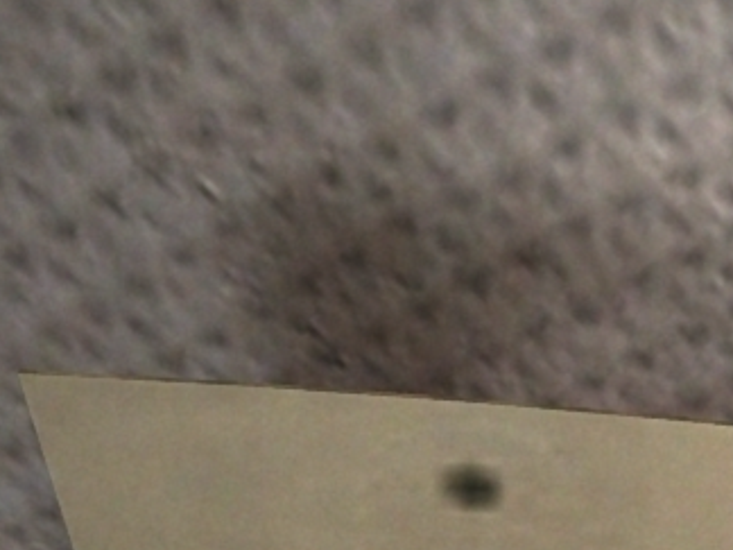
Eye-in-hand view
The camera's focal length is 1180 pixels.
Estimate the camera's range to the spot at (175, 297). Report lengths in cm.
16.0 centimetres
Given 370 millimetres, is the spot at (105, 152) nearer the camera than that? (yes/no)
yes
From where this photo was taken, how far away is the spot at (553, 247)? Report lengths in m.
0.149 metres
